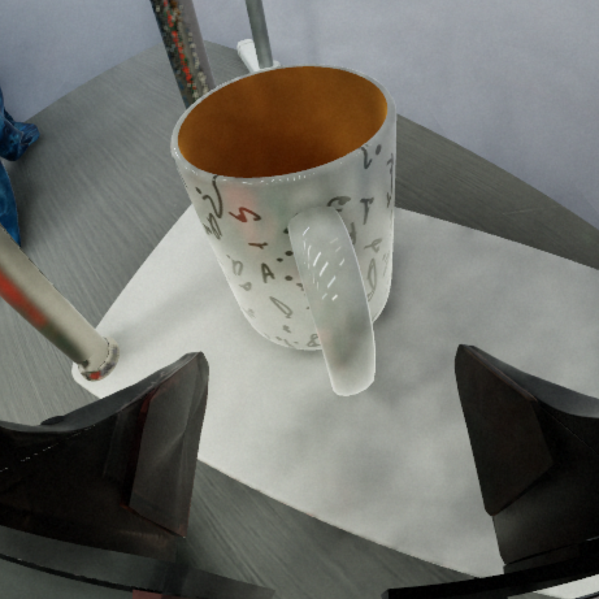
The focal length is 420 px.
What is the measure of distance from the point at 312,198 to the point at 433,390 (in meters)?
0.123

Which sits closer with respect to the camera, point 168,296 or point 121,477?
point 121,477

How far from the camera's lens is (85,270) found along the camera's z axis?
0.389 m

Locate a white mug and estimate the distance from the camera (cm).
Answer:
[296, 168], 22.6 cm

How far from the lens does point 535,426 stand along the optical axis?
7.8 centimetres

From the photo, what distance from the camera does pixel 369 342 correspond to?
0.445 ft

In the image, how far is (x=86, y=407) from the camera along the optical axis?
3.64 inches

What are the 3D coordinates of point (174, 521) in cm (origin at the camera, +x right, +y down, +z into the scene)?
(-3.8, 6.5, 11.0)

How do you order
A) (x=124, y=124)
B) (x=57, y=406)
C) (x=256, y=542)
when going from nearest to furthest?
1. (x=256, y=542)
2. (x=57, y=406)
3. (x=124, y=124)

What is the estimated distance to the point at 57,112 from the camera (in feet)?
2.109

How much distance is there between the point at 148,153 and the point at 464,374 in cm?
47.7

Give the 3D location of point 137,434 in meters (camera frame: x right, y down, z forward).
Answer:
(-0.041, 0.034, 0.098)

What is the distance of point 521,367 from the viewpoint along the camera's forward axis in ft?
0.665

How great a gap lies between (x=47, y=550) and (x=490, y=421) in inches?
4.33

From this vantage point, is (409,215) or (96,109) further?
(96,109)

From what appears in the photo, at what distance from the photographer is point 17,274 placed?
0.548 ft

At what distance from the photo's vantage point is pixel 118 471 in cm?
9.0

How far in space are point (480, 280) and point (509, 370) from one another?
14.6 centimetres
